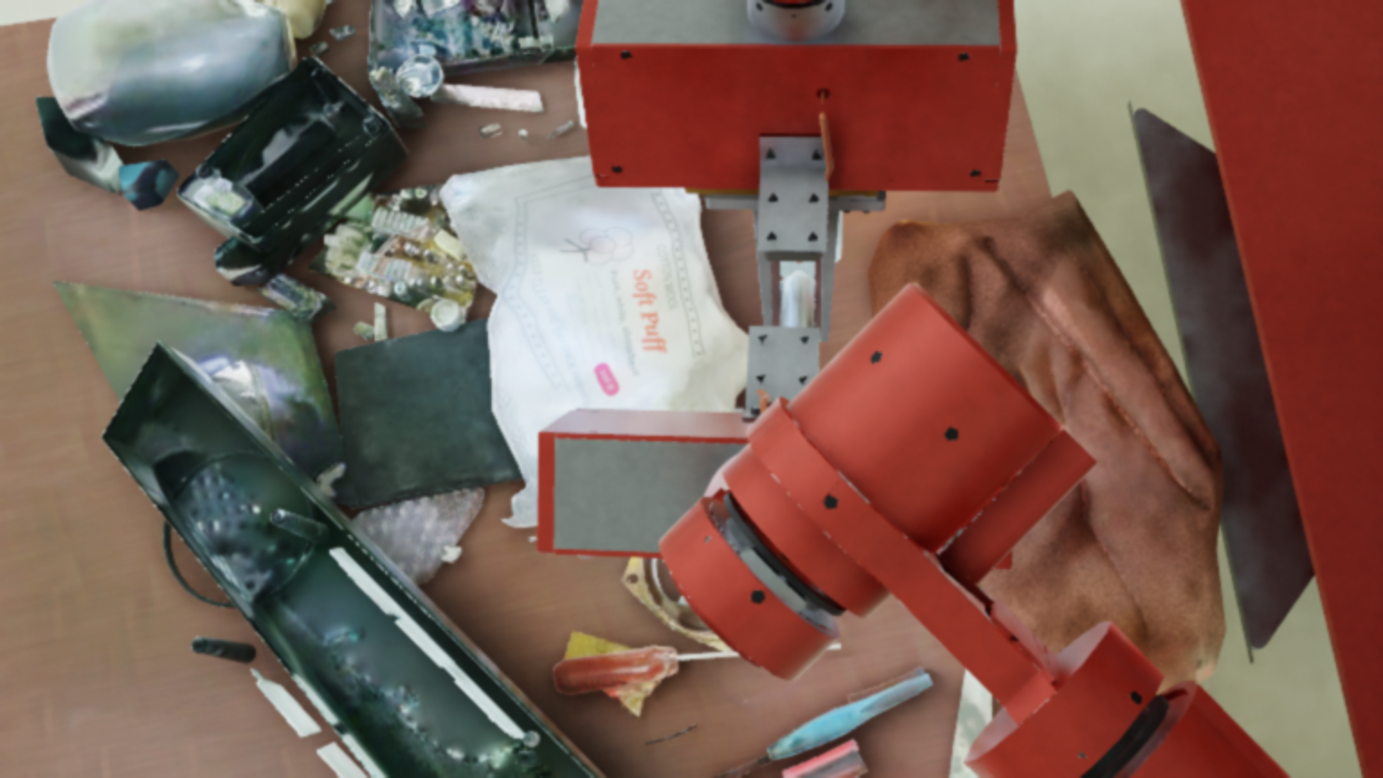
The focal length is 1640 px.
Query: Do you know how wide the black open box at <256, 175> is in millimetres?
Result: 75
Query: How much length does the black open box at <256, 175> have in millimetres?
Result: 106
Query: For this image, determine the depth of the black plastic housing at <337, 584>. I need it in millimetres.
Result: 859
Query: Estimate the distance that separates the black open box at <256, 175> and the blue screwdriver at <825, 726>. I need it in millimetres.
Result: 444
